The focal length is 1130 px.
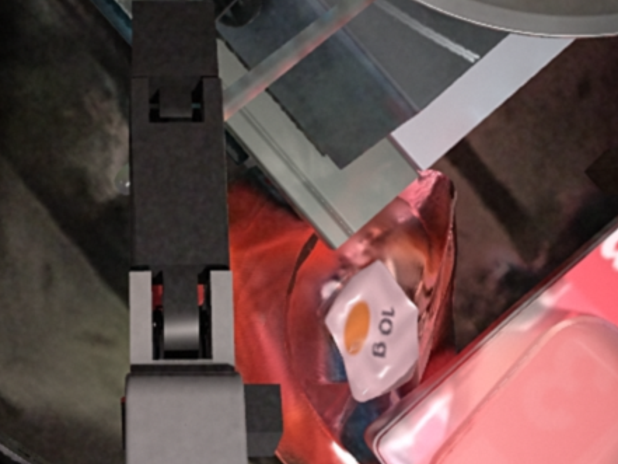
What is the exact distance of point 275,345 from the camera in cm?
87.0

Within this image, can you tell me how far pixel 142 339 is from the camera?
43.9 centimetres

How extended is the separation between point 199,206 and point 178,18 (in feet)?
0.33

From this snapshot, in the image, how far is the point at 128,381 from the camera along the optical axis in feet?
1.38

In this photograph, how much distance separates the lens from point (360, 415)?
104.4 cm

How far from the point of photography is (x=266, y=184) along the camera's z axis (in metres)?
0.97

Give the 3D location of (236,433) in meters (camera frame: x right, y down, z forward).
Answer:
(-0.027, 0.075, 0.416)

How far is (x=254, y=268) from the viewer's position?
0.90 meters

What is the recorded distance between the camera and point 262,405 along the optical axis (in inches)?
19.43

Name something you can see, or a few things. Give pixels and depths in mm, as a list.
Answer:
- pink plastic container (562, 410): 876 mm

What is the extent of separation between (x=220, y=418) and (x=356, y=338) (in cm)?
49.2

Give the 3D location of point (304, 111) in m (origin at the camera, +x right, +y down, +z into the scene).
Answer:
(-0.004, -0.085, 0.811)

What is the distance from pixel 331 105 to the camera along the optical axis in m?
0.80
